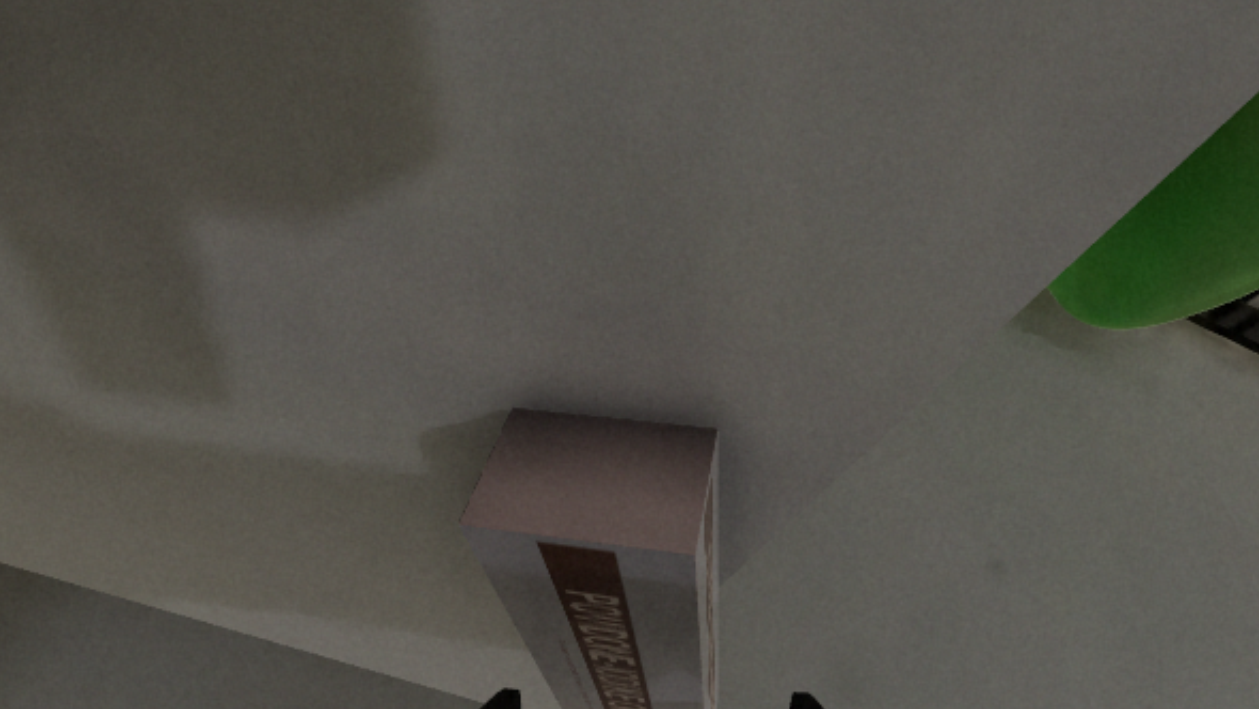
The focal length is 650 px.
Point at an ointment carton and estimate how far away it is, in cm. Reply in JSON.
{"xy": [615, 528], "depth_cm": 7.9}
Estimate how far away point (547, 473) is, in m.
0.085
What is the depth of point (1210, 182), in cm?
52.8
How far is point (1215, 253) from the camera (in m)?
0.500
